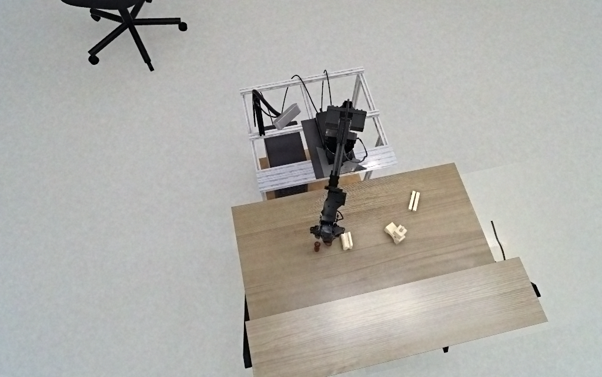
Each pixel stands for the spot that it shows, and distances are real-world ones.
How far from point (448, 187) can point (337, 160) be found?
0.535 meters

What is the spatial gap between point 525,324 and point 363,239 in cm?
50.4

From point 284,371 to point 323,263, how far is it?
0.355 m

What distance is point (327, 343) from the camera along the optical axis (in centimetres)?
104.7

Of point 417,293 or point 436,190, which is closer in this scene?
point 417,293

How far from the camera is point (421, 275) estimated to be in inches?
49.25

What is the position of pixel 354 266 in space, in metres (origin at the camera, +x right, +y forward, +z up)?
(0.170, 1.262, -0.248)

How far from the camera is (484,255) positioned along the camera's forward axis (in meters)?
1.278

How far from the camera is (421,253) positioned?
1281 millimetres

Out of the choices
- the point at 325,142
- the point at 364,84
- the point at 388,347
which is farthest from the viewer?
the point at 364,84

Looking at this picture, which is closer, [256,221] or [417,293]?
[417,293]

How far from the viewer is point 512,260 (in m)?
1.137

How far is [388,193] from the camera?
4.473ft

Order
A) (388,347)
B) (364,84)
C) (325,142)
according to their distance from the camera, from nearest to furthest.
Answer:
(388,347), (325,142), (364,84)

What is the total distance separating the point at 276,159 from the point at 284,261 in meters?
0.556

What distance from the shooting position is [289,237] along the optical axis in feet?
4.263

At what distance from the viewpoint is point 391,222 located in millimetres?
1290

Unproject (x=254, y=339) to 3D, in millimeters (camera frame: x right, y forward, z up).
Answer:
(-124, 1050, -400)

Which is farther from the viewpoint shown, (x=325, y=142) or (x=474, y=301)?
(x=325, y=142)

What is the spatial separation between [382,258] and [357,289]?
128 mm

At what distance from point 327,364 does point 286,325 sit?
14.6 centimetres

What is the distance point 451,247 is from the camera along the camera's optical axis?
128.9 cm

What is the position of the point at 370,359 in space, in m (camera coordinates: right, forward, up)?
(0.182, 1.032, -0.443)
